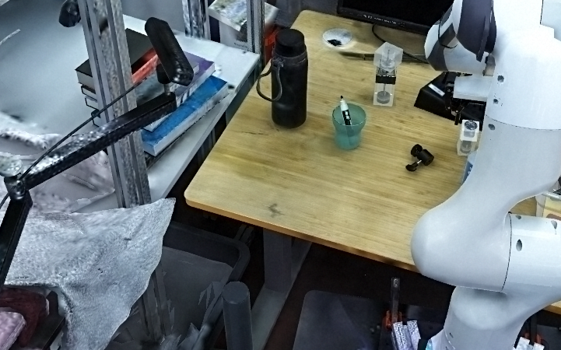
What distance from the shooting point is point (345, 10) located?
202.3 cm

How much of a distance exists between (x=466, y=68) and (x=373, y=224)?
1.268 feet

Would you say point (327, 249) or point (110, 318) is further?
point (327, 249)

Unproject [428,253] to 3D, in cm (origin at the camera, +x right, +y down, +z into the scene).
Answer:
(20.0, 10.6, 106.5)

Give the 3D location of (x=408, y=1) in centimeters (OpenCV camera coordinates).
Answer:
(32.0, -43.1, 195.3)

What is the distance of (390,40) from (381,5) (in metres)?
0.122

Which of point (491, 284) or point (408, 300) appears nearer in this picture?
point (491, 284)

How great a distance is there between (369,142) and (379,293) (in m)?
0.809

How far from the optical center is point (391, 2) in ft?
6.466

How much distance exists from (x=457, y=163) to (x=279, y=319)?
0.894m

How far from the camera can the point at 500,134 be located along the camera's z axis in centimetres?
100.3

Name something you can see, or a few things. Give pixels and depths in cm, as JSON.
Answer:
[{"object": "light grey cloth", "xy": [96, 267], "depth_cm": 158.2}, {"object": "tall clear container", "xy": [383, 99], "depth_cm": 188.1}]

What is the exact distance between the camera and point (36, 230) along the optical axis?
5.272 feet

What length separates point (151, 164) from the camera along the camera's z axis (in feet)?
5.975

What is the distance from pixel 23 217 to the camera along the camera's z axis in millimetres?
1229

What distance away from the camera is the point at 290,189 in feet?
5.605

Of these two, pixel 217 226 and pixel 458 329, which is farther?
pixel 217 226

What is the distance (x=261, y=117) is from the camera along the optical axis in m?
1.870
